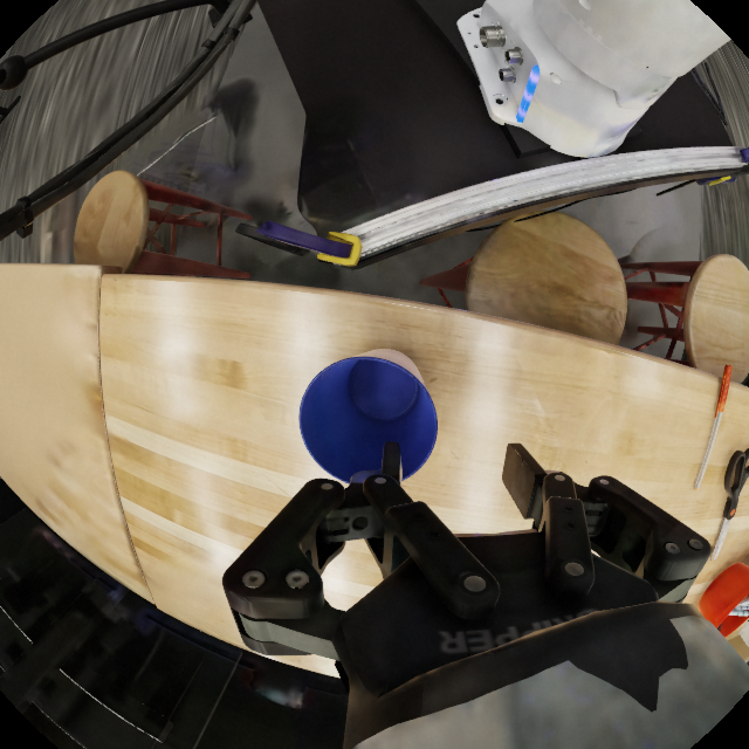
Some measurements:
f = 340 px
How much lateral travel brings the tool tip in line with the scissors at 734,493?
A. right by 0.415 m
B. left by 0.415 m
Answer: A.
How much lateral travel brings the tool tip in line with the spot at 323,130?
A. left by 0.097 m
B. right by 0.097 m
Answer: A.
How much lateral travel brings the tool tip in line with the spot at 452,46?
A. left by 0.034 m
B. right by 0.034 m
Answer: B.
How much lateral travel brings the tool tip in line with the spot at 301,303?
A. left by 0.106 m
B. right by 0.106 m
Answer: A.
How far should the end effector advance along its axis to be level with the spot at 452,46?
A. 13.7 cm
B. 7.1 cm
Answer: A.
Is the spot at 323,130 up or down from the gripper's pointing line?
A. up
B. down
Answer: A.
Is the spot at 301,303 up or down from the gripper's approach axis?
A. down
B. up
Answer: B.
